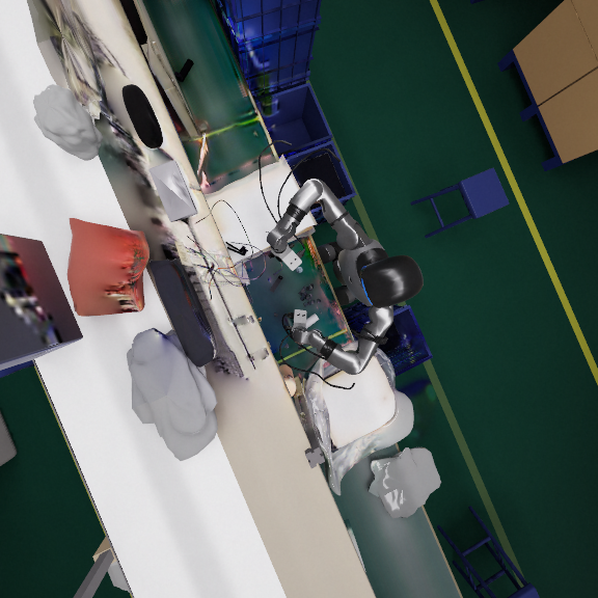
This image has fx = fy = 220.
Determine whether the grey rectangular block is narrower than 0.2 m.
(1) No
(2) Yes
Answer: 2
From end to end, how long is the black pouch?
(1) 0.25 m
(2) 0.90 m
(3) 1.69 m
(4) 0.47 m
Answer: 1
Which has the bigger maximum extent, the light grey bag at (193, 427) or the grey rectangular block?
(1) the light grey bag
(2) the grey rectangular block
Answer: 1
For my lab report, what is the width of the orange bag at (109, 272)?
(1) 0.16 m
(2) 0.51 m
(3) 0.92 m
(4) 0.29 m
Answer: 1
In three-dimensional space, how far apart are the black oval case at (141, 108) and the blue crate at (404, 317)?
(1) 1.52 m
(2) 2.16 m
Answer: 1
